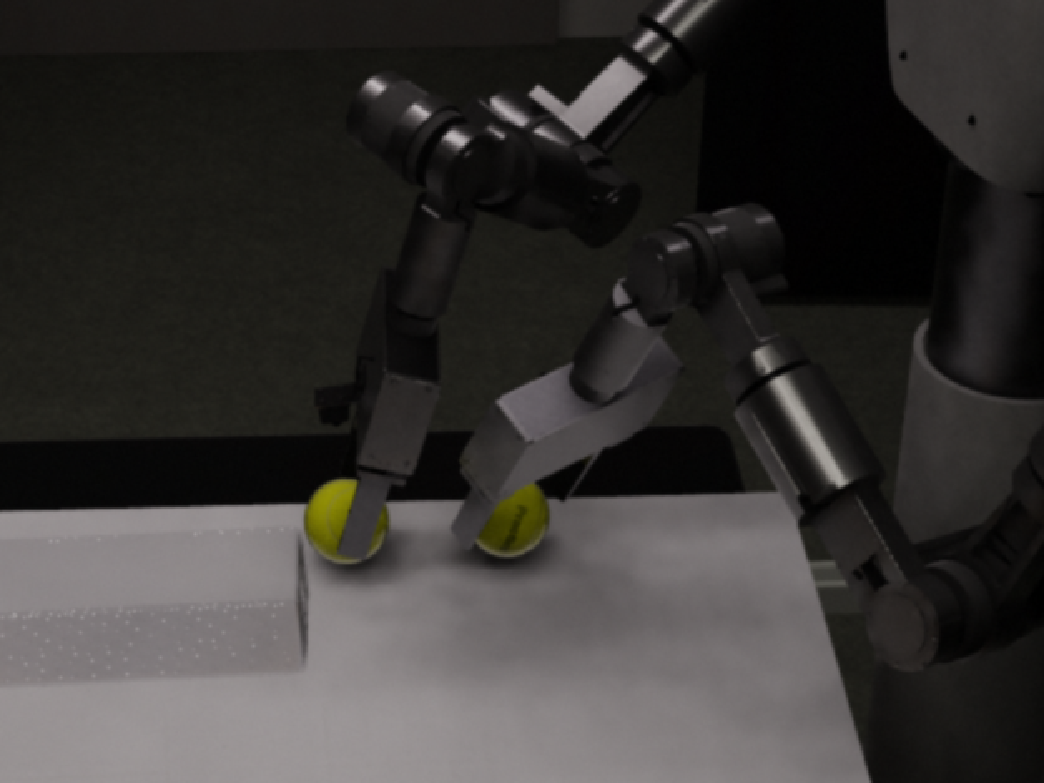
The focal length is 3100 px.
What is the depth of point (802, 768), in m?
2.279
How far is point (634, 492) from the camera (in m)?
2.891
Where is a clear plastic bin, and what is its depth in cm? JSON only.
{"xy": [59, 634], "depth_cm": 232.4}
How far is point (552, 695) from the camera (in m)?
2.350
